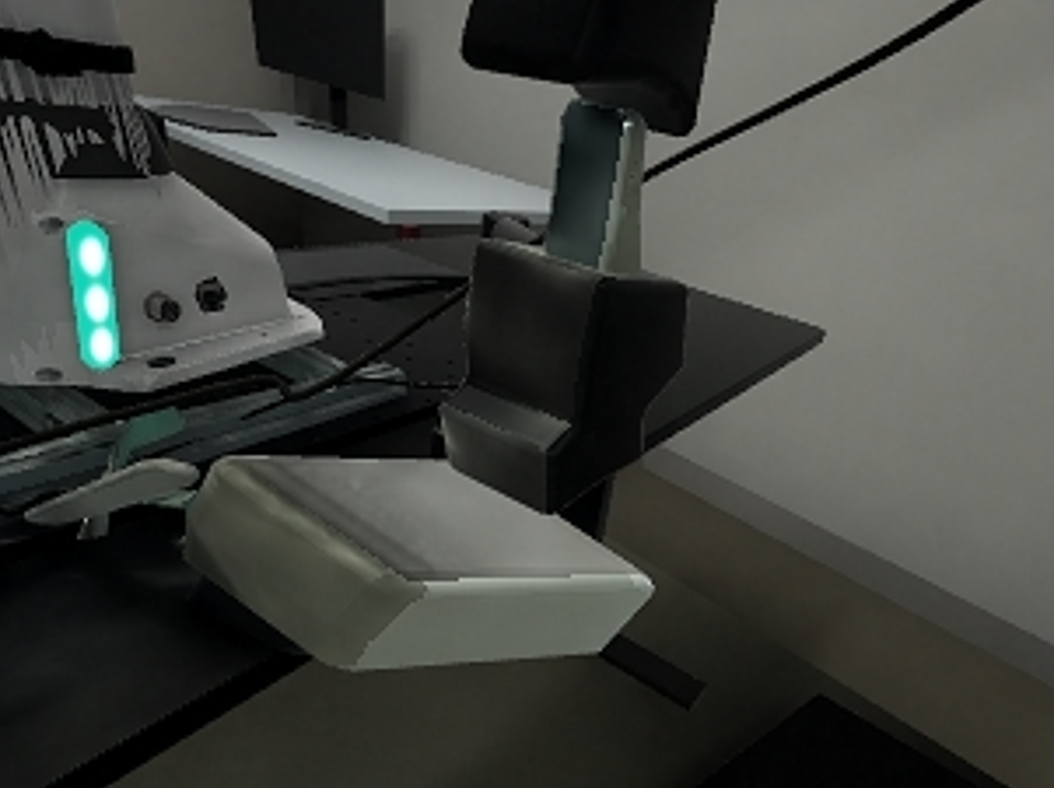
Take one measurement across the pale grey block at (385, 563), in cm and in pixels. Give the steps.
Real span ≈ 25.3 cm
Opposite edges: (56, 497), (633, 614)
Span in pixels = sqrt((633 - 56)^2 + (614 - 497)^2) = 589 px
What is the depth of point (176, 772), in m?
1.005
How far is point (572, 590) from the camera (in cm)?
24.9
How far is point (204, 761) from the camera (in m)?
1.026
